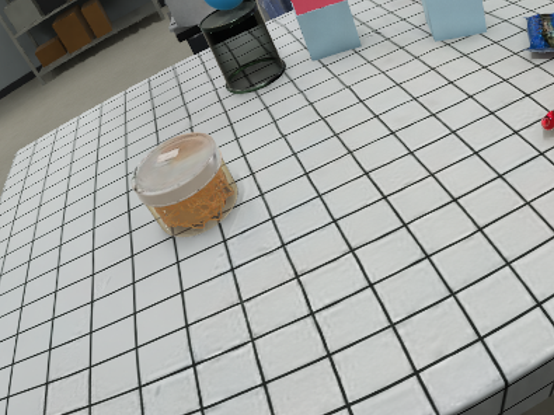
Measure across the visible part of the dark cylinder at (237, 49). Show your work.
True span ~ 7.7 cm
Edge pixels: (216, 59), (270, 35)
Span in pixels = sqrt((270 - 216)**2 + (59 - 35)**2) = 59 px
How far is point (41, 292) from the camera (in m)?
0.503
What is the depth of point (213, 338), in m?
0.366
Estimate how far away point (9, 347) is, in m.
0.460
